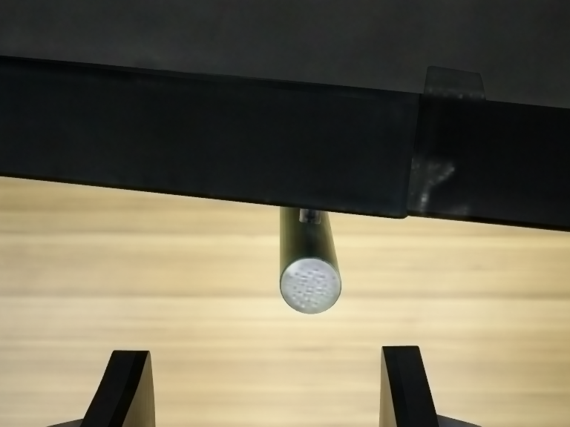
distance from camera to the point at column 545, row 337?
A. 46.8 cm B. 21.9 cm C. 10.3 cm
A
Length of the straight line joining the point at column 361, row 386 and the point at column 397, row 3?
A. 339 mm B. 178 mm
A
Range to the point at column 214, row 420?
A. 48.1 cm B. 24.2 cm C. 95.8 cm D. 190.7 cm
A
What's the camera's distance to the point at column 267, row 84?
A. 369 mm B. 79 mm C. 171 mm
C
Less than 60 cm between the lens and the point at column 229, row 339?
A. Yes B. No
A
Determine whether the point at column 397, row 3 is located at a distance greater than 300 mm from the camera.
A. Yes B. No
B
